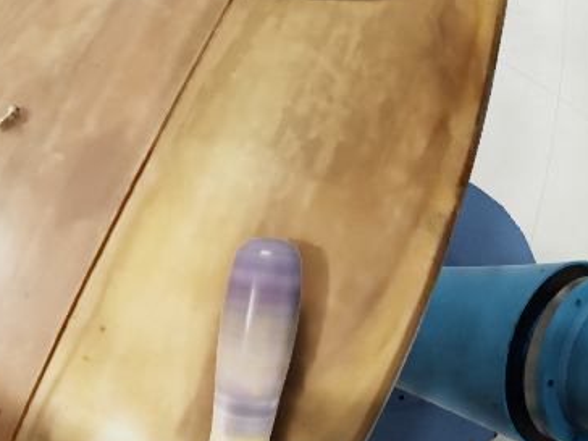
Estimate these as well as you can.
Is the surface at (272, 294) or is the surface at (428, 357) the farther one from the camera? Use a full sentence.
Answer:
When the surface at (272, 294) and the surface at (428, 357) are compared by camera distance, the farther is the surface at (428, 357).
In terms of distance to the camera, which is greater: the surface at (511, 411) or the surface at (417, 359)? Use a full sentence.
Answer:
Comparing the surface at (417, 359) and the surface at (511, 411), the more distant object is the surface at (417, 359).
The surface at (495, 380) — depth? Roughly is fine. Use a full sentence.
Answer:
Along the camera's viewing axis, the surface at (495, 380) is 33 centimetres out.
I'd like the distance from the camera to the surface at (243, 260). Roughly is fine. Use a full sentence.
Answer:
The distance between the lens and the surface at (243, 260) is 15 centimetres.
Give me the range from the camera to the surface at (254, 319). Roughly is fine. Use a full sentence.
Answer:
The camera sees the surface at (254, 319) at a depth of 15 centimetres.
